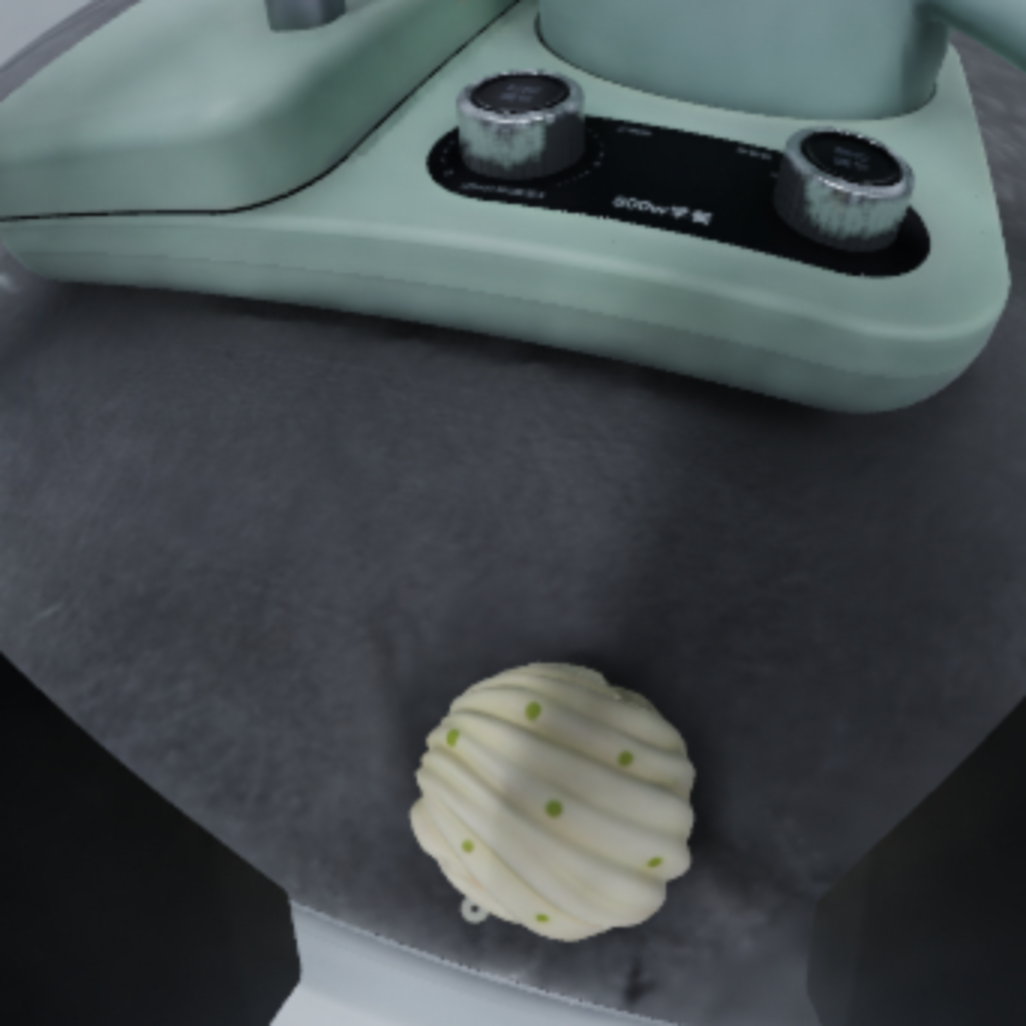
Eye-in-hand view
Q: Distance from camera: which is greater, the green pot at column 694, row 10 or the cream twisted bun at column 586, row 769?
A: the green pot
Q: Does the cream twisted bun at column 586, row 769 measure less than 2.7 cm from side to side? Answer yes or no.
A: no
Q: How far is the cream twisted bun at column 586, row 769 from the green pot at column 694, row 10 (centimeters)?
A: 20.0 cm
